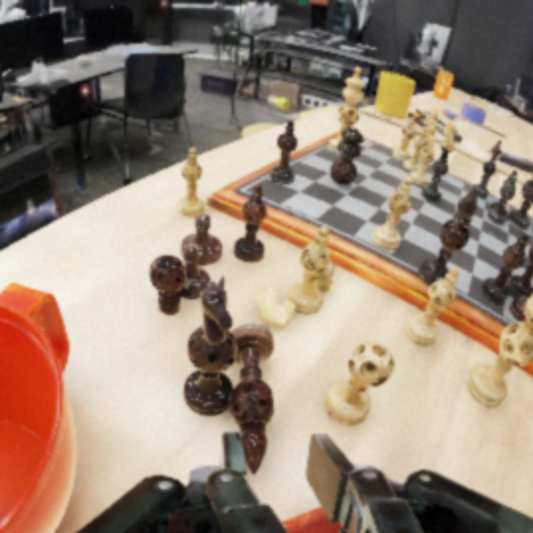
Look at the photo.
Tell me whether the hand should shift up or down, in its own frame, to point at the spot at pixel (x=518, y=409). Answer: Down
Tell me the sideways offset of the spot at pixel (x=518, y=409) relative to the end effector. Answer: Right: 21 cm
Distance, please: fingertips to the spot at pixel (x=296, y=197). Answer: Around 30 cm
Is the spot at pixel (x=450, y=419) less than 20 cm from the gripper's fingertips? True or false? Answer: True
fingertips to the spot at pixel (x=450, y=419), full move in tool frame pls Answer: Right: 14 cm, down: 2 cm, forward: 7 cm
